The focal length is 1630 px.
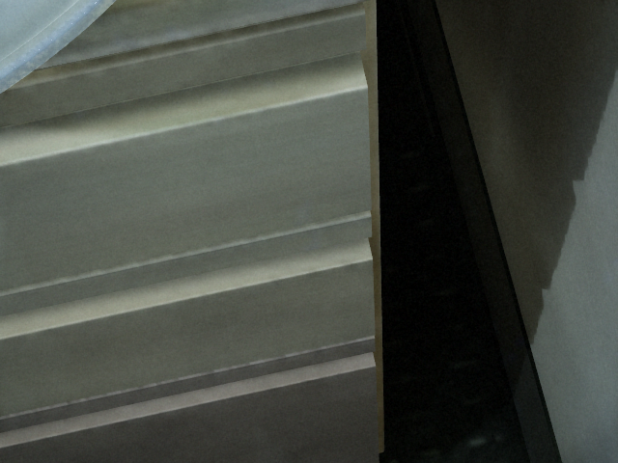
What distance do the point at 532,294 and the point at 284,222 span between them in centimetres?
39.0

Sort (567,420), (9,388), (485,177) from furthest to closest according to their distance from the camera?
(485,177) > (567,420) > (9,388)

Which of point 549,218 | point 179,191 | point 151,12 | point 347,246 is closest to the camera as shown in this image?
point 151,12

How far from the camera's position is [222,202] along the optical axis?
497 millimetres

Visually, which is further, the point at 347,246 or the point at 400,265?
the point at 400,265

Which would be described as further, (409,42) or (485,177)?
(409,42)

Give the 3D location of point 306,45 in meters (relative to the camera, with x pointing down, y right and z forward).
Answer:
(-0.047, -0.001, 0.413)

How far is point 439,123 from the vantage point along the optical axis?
1.095 meters

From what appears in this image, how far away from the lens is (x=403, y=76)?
1.137 m

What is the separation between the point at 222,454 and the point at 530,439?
261 millimetres

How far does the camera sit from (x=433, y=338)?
1049 millimetres

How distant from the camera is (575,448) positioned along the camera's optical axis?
85.9 cm

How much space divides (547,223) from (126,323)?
28.5 centimetres

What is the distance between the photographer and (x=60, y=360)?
23.94 inches

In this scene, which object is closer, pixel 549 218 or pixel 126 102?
pixel 126 102

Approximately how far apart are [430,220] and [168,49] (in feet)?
2.252

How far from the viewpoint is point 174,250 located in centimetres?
52.6

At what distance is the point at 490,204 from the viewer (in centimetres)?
96.6

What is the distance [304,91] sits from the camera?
1.453 feet

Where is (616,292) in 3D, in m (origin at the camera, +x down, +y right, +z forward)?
(0.025, 0.128, 0.679)

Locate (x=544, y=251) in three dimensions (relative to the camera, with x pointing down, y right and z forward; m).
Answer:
(0.010, 0.119, 0.826)

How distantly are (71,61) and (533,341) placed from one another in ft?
1.867

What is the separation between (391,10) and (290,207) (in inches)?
26.09
